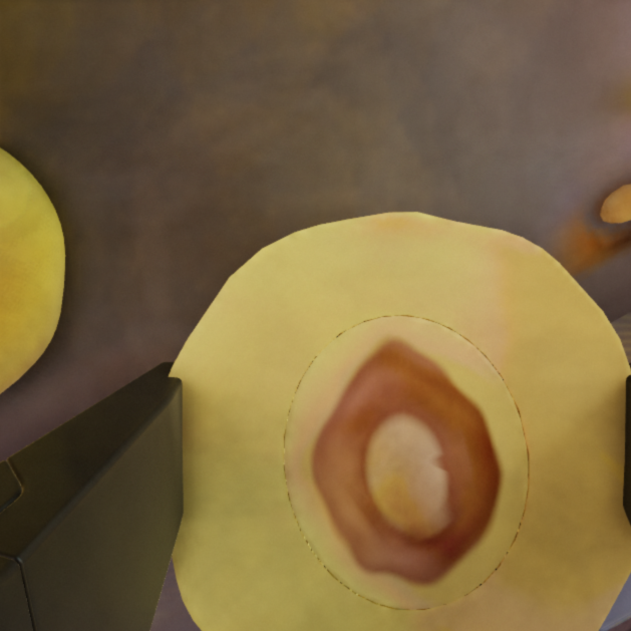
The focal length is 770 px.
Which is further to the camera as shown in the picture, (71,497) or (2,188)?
(2,188)

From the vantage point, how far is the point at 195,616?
10.0 centimetres

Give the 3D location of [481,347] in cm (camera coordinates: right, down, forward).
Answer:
(2.2, 0.4, 10.0)

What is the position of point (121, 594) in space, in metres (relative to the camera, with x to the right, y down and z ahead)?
(-0.020, 0.029, 0.080)

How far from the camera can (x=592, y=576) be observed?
0.102 meters

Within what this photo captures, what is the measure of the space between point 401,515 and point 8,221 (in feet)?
0.272

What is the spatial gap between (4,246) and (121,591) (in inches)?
2.88

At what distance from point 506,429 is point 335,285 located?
0.029 meters

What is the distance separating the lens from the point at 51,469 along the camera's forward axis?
7.3 centimetres

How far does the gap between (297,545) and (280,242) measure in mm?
40

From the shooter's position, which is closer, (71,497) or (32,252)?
(71,497)

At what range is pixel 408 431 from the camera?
10.1 centimetres

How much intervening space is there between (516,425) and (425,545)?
20mm

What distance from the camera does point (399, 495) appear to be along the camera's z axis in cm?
10.1

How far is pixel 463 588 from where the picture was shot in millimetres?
102

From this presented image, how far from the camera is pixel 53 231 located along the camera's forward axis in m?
0.143

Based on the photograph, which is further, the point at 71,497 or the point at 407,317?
the point at 407,317

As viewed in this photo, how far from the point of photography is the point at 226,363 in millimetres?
100

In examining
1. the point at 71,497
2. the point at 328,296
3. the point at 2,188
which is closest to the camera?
the point at 71,497

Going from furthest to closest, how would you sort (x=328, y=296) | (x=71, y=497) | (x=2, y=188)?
(x=2, y=188) > (x=328, y=296) > (x=71, y=497)

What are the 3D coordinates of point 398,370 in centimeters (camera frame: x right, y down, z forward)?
(1.1, 0.7, 10.0)

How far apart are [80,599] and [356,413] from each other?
0.043m

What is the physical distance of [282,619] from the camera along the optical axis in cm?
10.1
